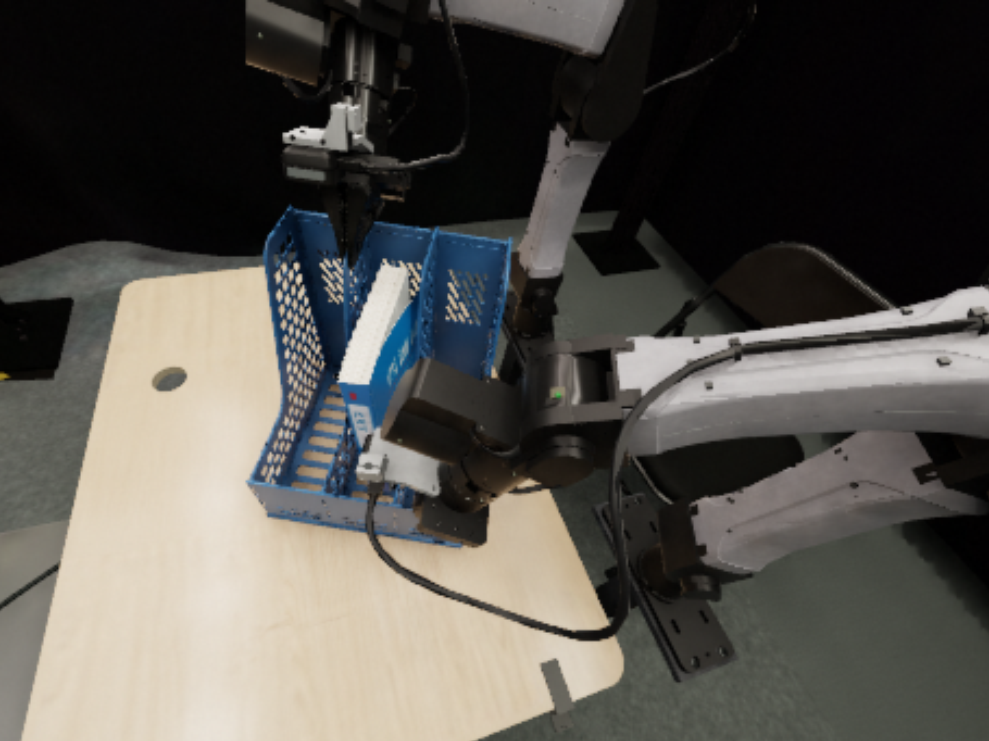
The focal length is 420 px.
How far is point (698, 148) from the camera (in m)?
1.626
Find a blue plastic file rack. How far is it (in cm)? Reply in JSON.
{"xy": [333, 337], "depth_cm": 63.6}
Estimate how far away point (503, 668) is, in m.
0.463
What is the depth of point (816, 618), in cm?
107.5
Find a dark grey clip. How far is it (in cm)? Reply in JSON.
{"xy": [561, 689], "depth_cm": 45.4}
